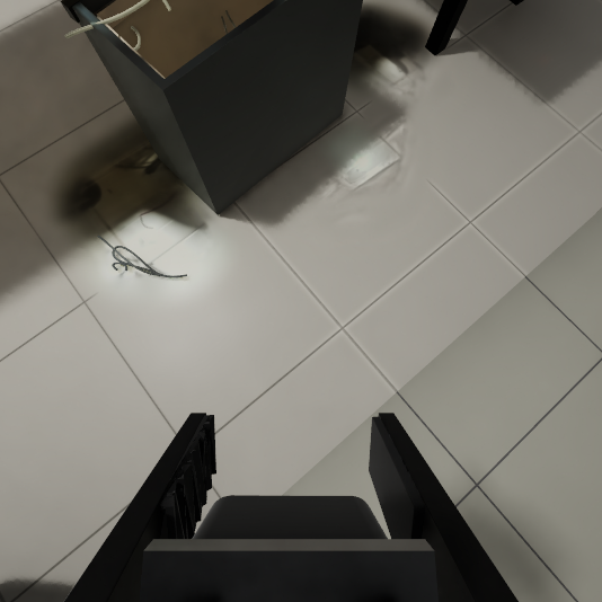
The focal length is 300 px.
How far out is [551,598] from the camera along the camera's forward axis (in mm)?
533

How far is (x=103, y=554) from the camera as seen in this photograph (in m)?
0.064

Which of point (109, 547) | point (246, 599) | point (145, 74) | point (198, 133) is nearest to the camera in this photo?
point (246, 599)

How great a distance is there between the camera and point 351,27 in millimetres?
597

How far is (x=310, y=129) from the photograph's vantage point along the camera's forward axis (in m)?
0.735

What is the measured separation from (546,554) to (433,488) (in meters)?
0.757

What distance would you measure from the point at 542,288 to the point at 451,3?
27.44 inches

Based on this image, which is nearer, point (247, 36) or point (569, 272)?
point (247, 36)

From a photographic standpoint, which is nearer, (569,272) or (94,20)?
(94,20)

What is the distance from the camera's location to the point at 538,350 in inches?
25.77

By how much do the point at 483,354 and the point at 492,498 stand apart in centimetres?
27.9

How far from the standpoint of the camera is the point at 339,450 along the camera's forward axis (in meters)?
0.585

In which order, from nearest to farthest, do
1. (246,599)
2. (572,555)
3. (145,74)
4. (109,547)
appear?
(246,599)
(109,547)
(145,74)
(572,555)

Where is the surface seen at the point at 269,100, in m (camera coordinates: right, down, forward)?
(-0.059, -0.365, 0.574)

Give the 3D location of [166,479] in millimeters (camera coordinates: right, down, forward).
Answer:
(-41, 54, 86)

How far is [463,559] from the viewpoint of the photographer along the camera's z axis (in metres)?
0.065

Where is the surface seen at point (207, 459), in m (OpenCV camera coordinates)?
(-0.038, 0.064, 0.116)

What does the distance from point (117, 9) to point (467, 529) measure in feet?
2.371

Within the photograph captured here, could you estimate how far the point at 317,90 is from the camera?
0.654 metres

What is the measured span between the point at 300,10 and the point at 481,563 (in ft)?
2.158

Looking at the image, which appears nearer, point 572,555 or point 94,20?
point 94,20

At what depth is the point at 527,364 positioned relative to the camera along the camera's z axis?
645mm

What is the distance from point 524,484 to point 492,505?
0.260 ft
